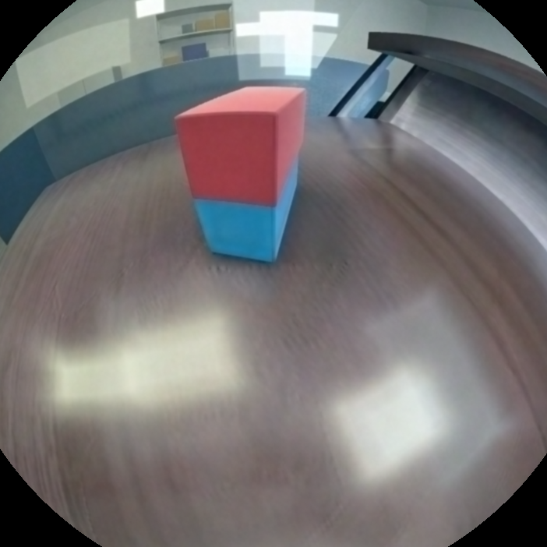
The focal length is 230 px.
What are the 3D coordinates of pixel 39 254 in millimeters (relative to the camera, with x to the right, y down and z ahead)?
(-159, -11, 96)

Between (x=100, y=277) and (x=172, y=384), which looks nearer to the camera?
(x=172, y=384)

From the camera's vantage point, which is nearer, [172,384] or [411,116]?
[172,384]

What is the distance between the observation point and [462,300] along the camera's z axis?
7.5cm

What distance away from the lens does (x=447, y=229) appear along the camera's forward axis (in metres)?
0.10

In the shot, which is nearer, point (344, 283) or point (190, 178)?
point (190, 178)

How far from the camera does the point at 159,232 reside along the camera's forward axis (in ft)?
0.33

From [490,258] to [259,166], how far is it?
0.448 feet

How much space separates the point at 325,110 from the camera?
1.315 feet

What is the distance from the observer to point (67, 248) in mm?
97

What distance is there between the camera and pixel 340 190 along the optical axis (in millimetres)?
121

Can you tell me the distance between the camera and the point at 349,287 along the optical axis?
81 mm

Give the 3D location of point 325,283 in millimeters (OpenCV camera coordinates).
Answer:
(19, 4, 83)

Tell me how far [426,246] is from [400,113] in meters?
0.27

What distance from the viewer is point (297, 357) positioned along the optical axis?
2.61 inches

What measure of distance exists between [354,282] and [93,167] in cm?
26.8

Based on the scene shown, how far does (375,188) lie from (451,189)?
0.262ft
